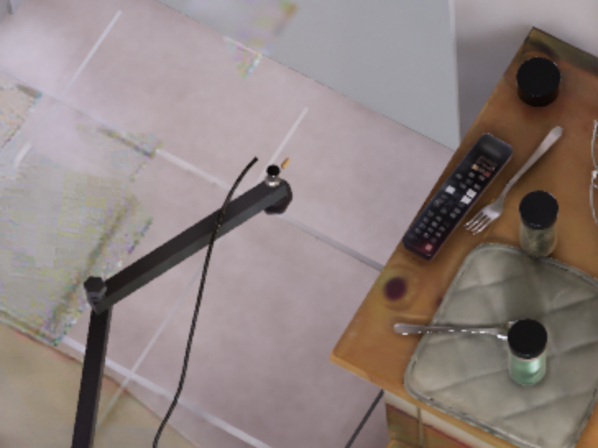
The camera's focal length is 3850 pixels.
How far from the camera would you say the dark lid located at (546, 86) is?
The dark lid located at (546, 86) sits about 4.48 metres away.
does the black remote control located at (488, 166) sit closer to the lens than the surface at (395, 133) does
Yes.
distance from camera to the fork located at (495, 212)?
Estimated at 4.44 metres.
